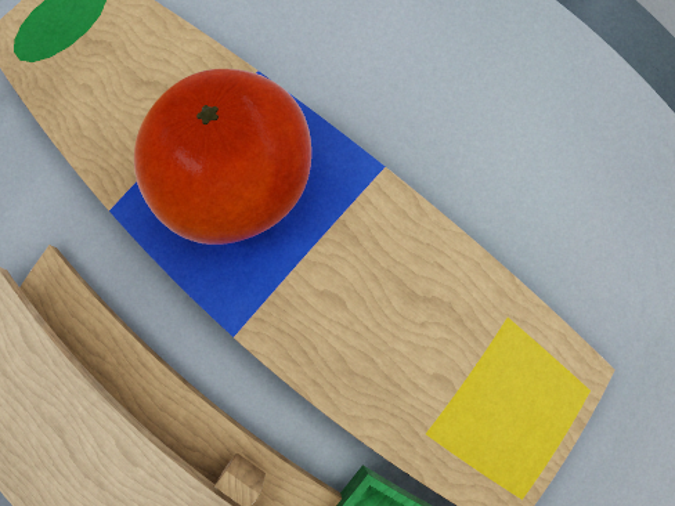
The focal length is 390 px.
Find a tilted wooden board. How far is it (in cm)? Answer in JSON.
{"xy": [8, 368], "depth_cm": 11.7}
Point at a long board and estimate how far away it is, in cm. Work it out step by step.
Position in the image: (86, 69)
Opposite edges: (217, 322), (360, 147)
Size in pixels = √((360 − 217)² + (322 − 147)²) = 226 px
True size ≈ 11.0 cm
Depth = focal length × true size / size in pixels = 390 × 11.0 / 226 = 19.0 cm
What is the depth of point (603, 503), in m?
0.173
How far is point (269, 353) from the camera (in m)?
0.165
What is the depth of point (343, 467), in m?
0.165
